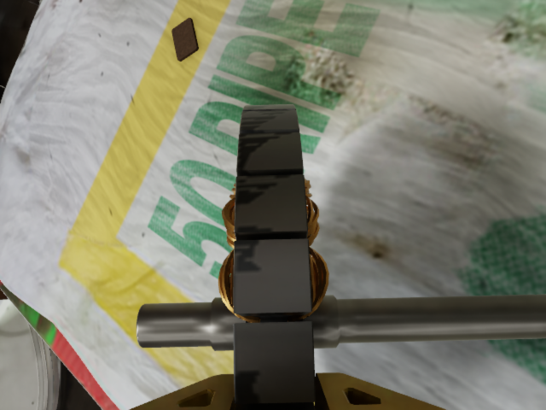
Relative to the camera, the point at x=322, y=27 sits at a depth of 0.23 meters.
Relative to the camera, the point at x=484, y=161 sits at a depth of 0.18 meters.
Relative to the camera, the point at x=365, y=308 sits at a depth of 0.13 meters.
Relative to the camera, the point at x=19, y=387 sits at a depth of 0.77 meters.
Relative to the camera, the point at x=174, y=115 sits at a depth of 0.28 meters.
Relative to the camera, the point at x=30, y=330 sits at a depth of 0.80 meters.
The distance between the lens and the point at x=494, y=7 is 0.19 meters.
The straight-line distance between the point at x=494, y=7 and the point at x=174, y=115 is 0.18 meters.
